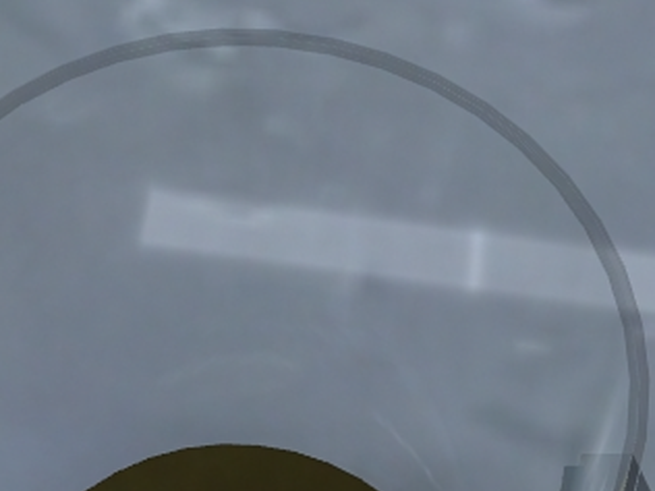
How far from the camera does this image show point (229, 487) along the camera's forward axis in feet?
0.668

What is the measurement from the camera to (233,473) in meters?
0.205

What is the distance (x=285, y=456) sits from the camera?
207 millimetres

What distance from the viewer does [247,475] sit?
0.671 ft

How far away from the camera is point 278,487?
20.4cm
